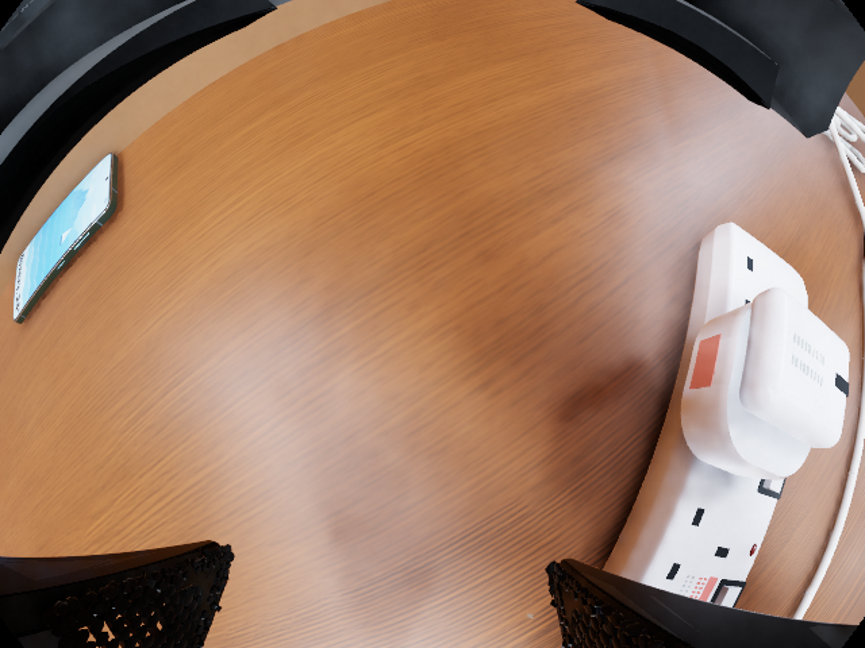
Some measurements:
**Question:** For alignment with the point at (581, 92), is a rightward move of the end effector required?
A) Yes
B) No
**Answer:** A)

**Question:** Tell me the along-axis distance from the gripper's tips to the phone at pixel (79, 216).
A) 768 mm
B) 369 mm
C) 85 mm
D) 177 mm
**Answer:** C)

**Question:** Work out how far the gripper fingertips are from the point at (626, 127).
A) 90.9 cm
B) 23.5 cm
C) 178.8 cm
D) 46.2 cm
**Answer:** B)

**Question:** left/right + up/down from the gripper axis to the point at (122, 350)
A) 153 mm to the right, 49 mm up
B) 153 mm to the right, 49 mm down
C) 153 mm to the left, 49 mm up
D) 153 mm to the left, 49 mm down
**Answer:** C)

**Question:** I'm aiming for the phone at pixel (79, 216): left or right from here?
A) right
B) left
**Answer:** B)

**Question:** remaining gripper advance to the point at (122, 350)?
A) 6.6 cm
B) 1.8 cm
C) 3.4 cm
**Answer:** A)

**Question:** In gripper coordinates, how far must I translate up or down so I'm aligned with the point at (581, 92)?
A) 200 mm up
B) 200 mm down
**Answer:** A)

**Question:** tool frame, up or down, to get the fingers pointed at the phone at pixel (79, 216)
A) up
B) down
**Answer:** A)

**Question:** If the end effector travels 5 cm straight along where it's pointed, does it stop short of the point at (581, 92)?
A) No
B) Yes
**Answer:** B)

